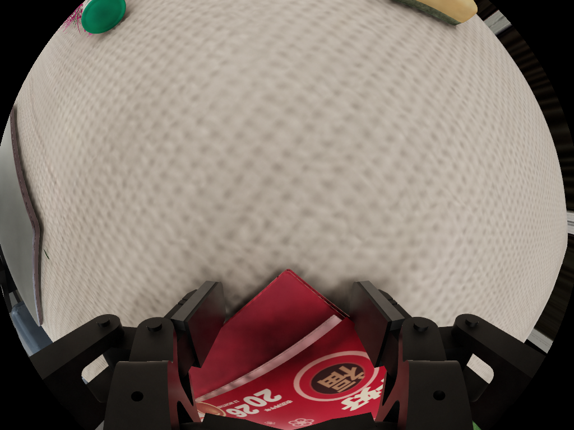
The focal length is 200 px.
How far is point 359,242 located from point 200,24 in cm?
15.3

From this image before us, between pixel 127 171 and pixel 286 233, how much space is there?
0.307 feet

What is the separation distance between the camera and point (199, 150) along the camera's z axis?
0.086 m

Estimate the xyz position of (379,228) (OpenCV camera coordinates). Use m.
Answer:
(0.045, 0.006, 0.092)

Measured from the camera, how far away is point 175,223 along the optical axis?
0.090 meters

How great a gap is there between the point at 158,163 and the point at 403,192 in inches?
4.90

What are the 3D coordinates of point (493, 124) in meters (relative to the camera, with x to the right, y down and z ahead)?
(0.156, -0.068, 0.085)

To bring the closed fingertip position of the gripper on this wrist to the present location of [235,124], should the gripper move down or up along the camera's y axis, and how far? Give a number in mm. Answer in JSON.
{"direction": "up", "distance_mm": 82}

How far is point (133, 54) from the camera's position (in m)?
0.076

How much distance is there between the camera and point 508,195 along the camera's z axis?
0.091m

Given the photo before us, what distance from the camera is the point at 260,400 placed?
0.086m

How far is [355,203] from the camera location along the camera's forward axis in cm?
9.1

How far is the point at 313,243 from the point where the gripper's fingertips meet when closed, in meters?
0.030

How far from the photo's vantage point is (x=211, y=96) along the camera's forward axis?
3.21 inches

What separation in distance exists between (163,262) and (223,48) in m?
0.118

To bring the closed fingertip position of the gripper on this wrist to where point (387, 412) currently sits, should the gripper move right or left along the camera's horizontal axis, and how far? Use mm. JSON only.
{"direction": "right", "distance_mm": 22}

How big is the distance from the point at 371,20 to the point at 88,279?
26.3cm

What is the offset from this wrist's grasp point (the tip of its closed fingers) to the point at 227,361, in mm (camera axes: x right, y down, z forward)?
(-33, 40, 0)

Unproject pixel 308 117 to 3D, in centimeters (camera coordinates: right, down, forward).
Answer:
(1.0, -4.5, 8.6)

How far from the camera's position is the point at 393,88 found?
8.4cm

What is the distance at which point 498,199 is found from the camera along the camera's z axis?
0.299ft

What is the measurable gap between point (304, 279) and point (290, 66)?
0.105 m
